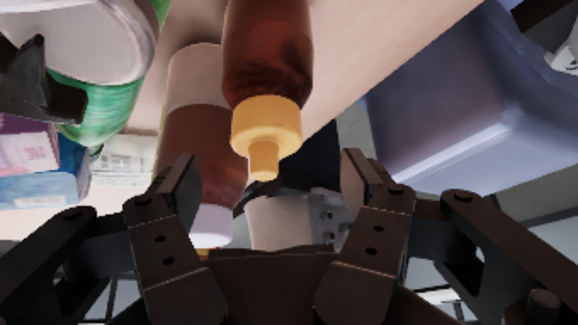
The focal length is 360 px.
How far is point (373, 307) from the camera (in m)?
0.06
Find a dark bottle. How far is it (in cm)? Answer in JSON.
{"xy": [272, 46], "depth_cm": 20.0}
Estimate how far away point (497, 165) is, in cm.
44.7
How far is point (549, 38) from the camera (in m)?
0.26
